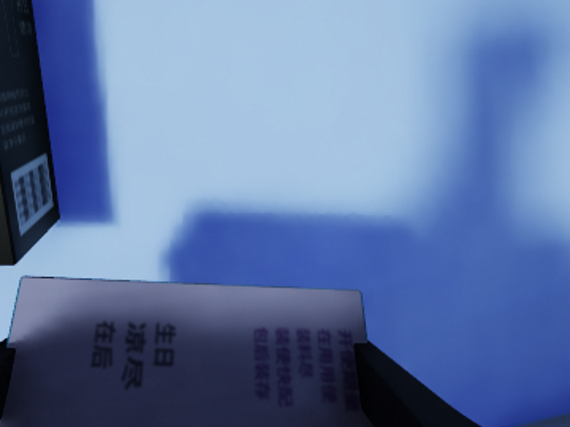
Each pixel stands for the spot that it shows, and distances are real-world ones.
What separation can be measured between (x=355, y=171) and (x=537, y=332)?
0.290ft

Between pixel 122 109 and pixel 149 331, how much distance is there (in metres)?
0.08

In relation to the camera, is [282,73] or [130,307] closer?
[130,307]

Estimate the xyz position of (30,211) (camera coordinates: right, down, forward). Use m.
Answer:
(-0.068, -0.001, 0.129)

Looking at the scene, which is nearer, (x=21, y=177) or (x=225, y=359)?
(x=225, y=359)

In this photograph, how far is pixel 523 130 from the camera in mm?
169

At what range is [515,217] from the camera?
17.7 cm

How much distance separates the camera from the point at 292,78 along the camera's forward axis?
154 mm

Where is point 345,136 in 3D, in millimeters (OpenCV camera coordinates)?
(18, -24, 162)

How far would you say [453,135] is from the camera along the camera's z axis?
0.545 ft

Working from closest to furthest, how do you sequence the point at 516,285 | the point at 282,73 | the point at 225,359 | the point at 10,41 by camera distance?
the point at 225,359 → the point at 10,41 → the point at 282,73 → the point at 516,285

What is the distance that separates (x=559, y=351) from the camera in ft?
0.64

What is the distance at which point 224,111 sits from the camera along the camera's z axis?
0.505 feet

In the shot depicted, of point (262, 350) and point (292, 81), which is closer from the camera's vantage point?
point (262, 350)

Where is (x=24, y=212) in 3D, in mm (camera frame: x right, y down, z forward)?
(-67, 0, 124)

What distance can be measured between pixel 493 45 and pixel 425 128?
30mm

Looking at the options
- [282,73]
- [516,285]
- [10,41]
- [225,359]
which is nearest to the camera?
[225,359]

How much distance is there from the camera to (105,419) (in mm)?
83

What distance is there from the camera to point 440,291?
0.597 feet

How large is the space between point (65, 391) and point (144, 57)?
0.325ft

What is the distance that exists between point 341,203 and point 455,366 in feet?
0.24

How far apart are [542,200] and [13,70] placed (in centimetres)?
16.2

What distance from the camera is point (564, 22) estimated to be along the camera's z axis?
6.32 inches
